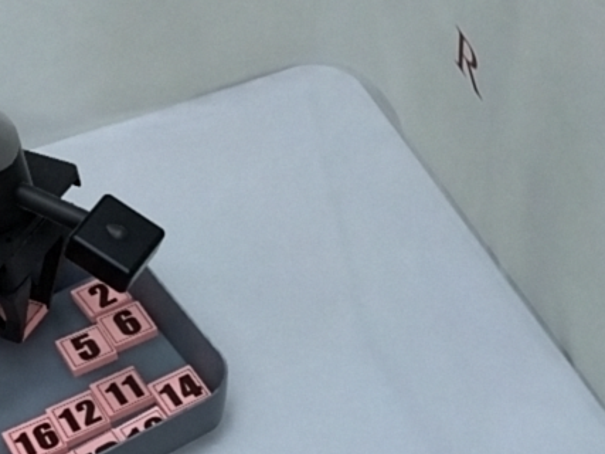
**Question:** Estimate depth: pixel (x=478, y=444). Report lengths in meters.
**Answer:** 0.858 metres or so.

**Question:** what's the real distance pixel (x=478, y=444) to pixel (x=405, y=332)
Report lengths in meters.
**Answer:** Estimated: 0.104 metres.

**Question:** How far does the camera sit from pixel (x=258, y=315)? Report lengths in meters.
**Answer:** 0.953 metres, roughly.

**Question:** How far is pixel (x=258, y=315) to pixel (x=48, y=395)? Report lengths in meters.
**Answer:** Approximately 0.145 metres.

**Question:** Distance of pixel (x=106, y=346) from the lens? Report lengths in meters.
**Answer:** Roughly 0.927 metres.

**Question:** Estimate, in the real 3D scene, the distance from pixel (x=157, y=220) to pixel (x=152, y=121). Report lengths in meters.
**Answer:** 0.113 metres

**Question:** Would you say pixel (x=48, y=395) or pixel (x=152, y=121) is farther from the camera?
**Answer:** Pixel (x=152, y=121) is further.

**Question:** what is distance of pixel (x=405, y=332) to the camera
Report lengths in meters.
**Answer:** Close to 0.931 metres.

